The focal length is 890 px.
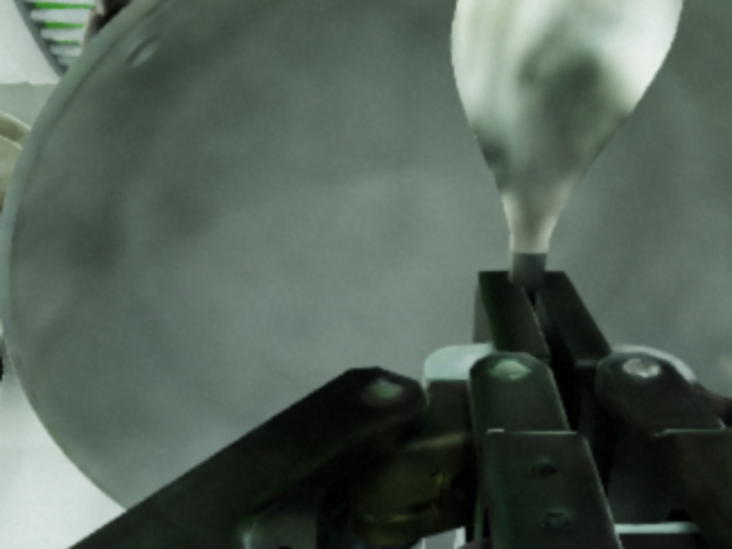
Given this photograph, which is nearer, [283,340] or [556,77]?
[556,77]

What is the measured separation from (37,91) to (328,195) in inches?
3.67

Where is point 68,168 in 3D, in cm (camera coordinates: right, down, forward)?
(-6.6, -2.4, 20.0)

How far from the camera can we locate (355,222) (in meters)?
0.244

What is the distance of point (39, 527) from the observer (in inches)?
13.71

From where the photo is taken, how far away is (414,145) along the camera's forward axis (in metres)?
0.231

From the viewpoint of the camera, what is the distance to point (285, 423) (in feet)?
0.360

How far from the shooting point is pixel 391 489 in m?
0.117

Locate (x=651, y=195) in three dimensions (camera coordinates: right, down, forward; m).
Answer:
(0.080, -0.022, 0.247)

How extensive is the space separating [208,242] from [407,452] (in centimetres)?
14.1

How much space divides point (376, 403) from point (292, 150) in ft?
0.414

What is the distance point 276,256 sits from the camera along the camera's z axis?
0.248m

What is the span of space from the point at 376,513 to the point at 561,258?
15.2 centimetres

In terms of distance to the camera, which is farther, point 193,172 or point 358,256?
point 358,256

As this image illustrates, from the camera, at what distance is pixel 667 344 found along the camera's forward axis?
26.8cm

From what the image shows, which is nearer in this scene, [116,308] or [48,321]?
[48,321]

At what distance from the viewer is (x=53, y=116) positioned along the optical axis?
0.573 ft

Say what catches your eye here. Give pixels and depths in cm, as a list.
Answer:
- spoon (581,30): 13.9 cm
